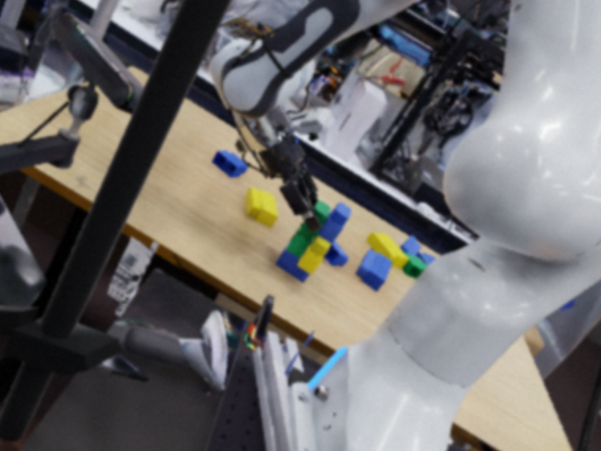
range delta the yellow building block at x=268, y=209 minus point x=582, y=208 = 72.1 cm
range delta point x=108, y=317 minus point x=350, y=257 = 57.1 cm
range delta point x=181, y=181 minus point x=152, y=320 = 43.4 cm
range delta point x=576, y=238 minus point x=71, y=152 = -13.7 cm
